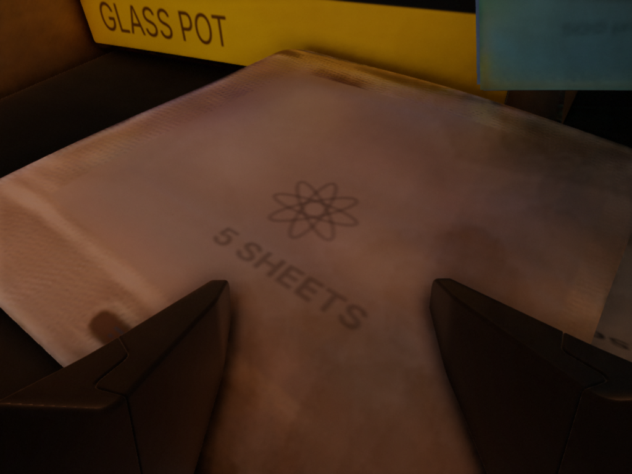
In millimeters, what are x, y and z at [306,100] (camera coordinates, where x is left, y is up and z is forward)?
(4, 57, 183)

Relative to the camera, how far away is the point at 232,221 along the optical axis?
5.15 inches

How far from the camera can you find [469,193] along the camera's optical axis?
144mm

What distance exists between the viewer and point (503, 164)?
0.511 ft

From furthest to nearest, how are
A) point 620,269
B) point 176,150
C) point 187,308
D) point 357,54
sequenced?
1. point 357,54
2. point 620,269
3. point 176,150
4. point 187,308

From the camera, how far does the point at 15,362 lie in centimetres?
11.1

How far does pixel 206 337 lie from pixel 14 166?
17.5 cm

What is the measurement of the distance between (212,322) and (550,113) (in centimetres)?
20.8

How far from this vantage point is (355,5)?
8.68 inches

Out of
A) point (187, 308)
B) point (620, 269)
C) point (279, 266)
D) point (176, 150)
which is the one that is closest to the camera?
point (187, 308)

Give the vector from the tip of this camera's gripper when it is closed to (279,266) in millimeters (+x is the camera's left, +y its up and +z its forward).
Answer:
(13, 8, 9)

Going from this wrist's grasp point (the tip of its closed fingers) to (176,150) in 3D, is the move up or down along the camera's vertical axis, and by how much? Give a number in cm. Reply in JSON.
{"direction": "up", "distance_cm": 4.6}

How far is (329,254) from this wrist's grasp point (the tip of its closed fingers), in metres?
0.016

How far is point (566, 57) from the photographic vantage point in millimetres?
92

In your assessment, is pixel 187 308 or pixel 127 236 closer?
pixel 187 308

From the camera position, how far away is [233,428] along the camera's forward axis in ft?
0.294

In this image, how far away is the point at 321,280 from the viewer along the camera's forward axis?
115 millimetres

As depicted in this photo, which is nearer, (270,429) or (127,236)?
(270,429)

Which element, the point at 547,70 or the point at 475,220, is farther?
the point at 475,220

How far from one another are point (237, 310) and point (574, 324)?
3.40 inches

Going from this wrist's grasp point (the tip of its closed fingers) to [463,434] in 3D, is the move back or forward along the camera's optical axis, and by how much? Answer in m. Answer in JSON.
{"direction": "back", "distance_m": 0.020}

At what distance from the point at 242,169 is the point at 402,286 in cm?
6.8

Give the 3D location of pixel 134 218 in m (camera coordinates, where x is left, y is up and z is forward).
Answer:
(0.054, 0.005, 0.132)

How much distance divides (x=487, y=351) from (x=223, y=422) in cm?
5.4

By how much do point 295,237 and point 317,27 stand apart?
156mm

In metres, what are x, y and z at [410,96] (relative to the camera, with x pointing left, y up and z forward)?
(-0.040, 0.060, 0.189)

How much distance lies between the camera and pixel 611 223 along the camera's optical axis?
0.469ft
